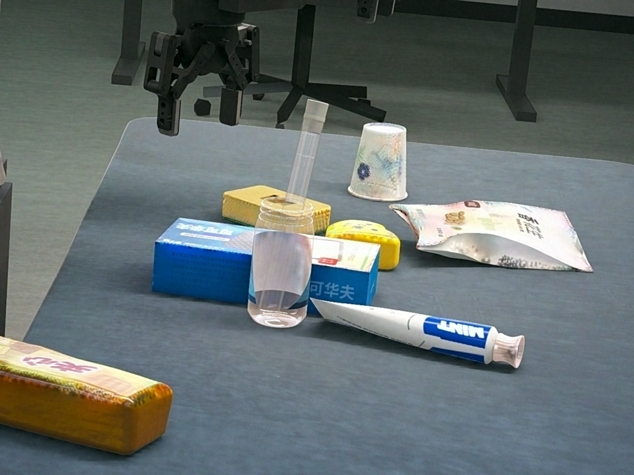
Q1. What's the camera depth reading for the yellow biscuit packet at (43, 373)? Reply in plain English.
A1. Its depth is about 1.43 m.

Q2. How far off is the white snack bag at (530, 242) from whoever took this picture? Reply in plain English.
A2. The white snack bag at (530, 242) sits about 2.01 m away.

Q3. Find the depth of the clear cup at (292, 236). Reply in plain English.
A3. 1.71 m.

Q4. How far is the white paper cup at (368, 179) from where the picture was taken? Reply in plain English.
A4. About 2.22 m.

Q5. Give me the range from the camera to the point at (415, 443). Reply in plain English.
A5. It's roughly 1.50 m from the lens.

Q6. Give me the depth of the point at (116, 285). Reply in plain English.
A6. About 1.82 m from the camera.

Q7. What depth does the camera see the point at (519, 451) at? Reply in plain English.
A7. I'd estimate 1.50 m.

